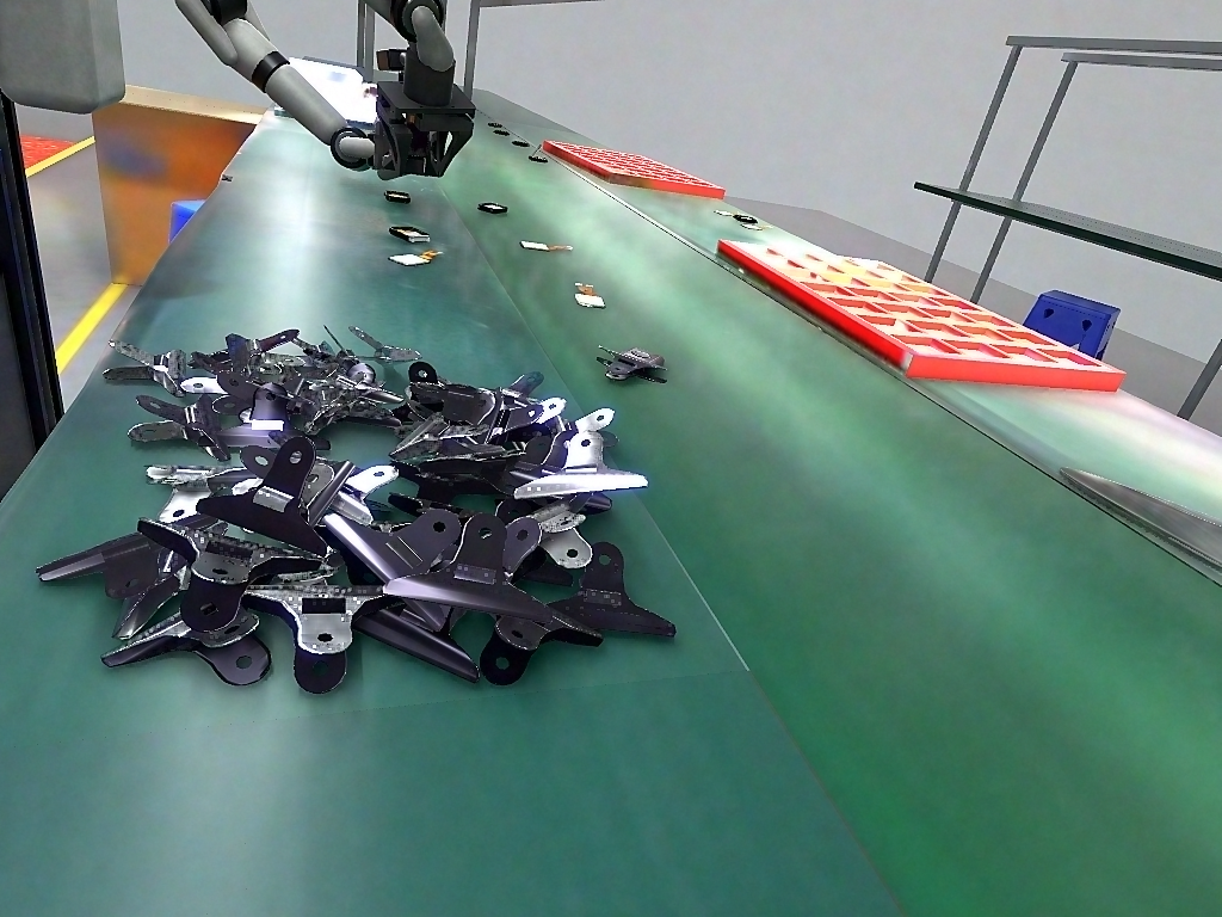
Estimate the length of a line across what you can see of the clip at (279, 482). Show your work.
True span ~ 4.7 cm
Opposite edges: (261, 534), (297, 435)
Apparent span = sqrt((297 - 261)**2 + (534 - 435)**2) = 105 px
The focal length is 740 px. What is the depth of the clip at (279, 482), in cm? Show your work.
Depth = focal length * true span / apparent span = 740 * 4.7 / 105 = 33.1 cm
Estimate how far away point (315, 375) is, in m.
0.50
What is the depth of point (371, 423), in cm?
49.6
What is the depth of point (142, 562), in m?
0.32
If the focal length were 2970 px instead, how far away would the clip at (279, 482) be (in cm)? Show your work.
Depth = focal length * true span / apparent span = 2970 * 4.7 / 105 = 132.9 cm
